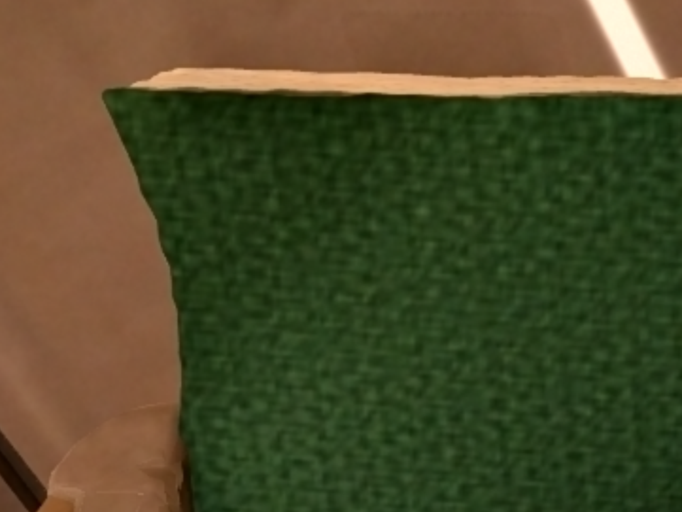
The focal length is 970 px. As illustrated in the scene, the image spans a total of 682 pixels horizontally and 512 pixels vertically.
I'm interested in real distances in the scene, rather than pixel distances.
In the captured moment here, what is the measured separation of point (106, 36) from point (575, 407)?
0.156 m

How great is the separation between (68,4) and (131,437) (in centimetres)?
13.9

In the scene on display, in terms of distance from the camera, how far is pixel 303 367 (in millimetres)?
108

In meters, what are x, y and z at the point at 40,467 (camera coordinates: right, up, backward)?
(-0.075, -0.053, -0.256)

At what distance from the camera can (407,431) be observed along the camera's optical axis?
10.9 cm

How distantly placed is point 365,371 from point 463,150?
27 mm

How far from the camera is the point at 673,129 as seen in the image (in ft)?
0.313

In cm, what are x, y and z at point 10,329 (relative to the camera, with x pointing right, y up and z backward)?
(-7.9, -1.8, -24.6)

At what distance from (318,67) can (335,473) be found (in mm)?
128

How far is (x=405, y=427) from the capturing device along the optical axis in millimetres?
109

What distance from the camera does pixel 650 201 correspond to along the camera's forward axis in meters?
0.098

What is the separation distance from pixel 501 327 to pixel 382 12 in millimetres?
128

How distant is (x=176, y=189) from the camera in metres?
0.104

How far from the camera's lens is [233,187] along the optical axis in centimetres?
10.3

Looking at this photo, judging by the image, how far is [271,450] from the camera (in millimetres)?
111

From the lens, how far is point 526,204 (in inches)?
3.91

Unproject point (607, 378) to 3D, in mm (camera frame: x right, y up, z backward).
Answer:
(29, -13, -104)
